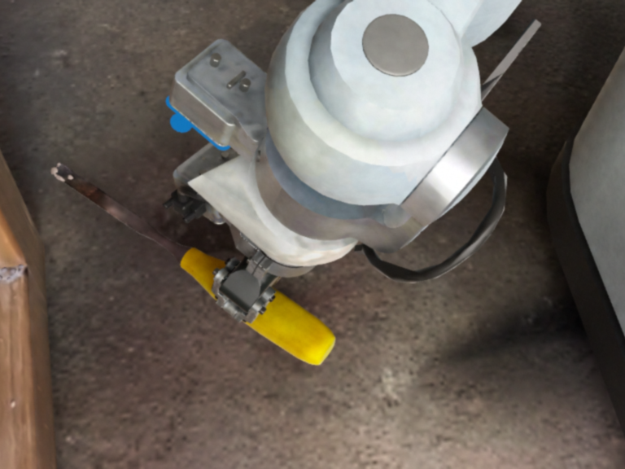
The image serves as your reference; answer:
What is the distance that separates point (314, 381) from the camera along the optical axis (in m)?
0.599

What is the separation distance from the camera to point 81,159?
2.318ft

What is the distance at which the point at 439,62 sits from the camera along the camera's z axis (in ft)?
0.932

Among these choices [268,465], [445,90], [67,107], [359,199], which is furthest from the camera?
[67,107]

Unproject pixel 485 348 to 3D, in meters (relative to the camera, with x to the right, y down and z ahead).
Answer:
(0.148, 0.097, 0.622)

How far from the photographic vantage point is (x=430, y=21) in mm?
288

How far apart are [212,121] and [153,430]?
29.2cm

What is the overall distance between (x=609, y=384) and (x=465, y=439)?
4.70 inches

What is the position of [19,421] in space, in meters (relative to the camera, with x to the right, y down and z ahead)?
(-0.199, 0.127, 0.504)

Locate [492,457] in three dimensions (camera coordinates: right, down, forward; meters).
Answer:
(0.142, 0.176, 0.572)

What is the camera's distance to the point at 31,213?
671 millimetres

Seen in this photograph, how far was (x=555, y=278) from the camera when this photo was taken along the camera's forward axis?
66.3cm

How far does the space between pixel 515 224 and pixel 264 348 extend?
268 mm

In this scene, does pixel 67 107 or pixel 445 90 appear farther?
pixel 67 107

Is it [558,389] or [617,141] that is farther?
[558,389]

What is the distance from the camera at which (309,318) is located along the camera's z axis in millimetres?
562

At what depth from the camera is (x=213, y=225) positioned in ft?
2.219

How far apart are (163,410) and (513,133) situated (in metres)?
0.441

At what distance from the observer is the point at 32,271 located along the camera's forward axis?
1.935ft

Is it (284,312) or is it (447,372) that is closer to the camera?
(284,312)

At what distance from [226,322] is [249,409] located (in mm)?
79

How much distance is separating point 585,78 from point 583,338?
1.050 ft

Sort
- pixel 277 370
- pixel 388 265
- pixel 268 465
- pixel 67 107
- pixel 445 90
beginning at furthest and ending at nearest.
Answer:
pixel 67 107, pixel 277 370, pixel 268 465, pixel 388 265, pixel 445 90
